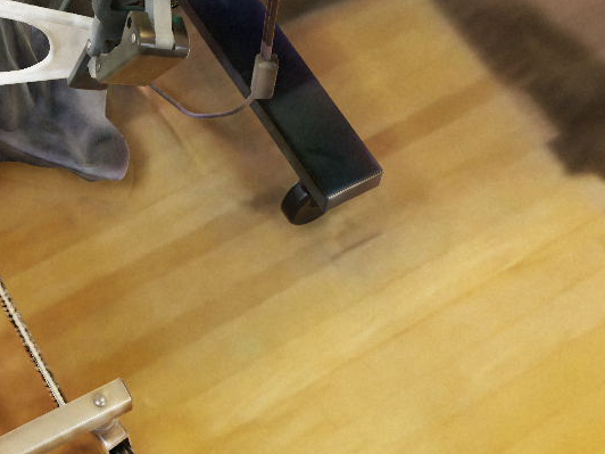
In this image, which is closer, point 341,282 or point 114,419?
point 114,419

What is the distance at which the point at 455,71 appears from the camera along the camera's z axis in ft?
5.06

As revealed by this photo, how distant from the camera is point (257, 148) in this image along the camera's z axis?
145.8 cm

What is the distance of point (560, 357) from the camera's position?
137.9 cm

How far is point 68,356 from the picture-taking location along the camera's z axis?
1.31 meters

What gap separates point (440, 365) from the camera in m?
1.36

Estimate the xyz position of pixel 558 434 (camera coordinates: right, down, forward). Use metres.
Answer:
(0.262, 0.212, 1.338)

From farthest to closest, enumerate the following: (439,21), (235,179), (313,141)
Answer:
(439,21) → (235,179) → (313,141)

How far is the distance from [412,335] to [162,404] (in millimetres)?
276

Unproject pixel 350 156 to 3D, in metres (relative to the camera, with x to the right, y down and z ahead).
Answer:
(0.049, -0.072, 1.313)

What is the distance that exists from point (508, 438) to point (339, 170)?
32.4cm

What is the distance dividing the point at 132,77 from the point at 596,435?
2.790ft

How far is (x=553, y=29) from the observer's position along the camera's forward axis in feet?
5.22

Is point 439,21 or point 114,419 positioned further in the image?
point 439,21

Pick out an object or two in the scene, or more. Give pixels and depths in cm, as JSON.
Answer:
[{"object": "white clothes hanger", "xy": [66, 32], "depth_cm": 67.8}]

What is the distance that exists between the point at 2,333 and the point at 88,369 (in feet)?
0.32

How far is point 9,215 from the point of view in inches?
54.30

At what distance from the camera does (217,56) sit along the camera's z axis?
1379mm
